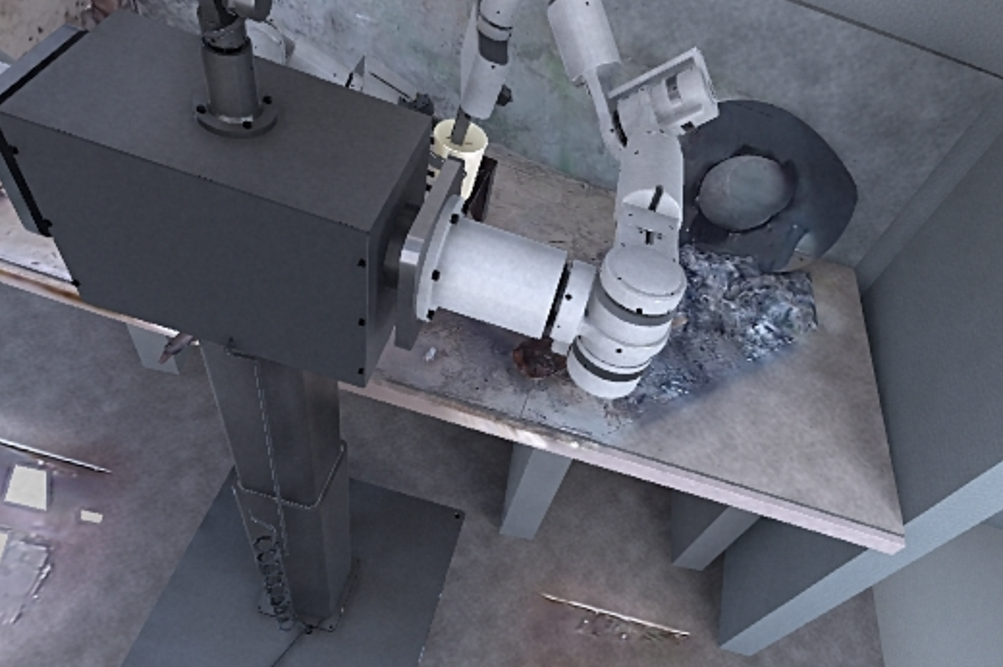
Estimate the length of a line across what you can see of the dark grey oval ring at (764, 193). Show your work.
True size ≈ 31.8 cm
Edges: (747, 258), (787, 111)
Size in the image = √((787 - 747)² + (258 - 111)²) = 152 px
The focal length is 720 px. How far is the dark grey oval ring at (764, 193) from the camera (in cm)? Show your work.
Depth = focal length × true size / size in the image = 720 × 31.8 / 152 = 150.6 cm
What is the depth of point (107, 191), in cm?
61.3
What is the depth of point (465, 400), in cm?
129.6
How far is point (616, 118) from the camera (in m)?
0.923
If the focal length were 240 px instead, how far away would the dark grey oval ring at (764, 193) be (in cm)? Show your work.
Depth = focal length × true size / size in the image = 240 × 31.8 / 152 = 50.2 cm
